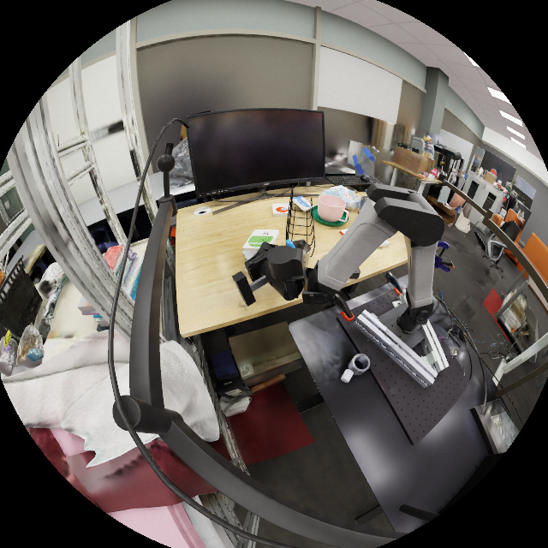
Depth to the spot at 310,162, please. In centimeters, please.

99.8 cm

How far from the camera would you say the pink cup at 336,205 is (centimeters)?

89.2 cm

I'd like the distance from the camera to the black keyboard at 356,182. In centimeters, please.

110.5 cm

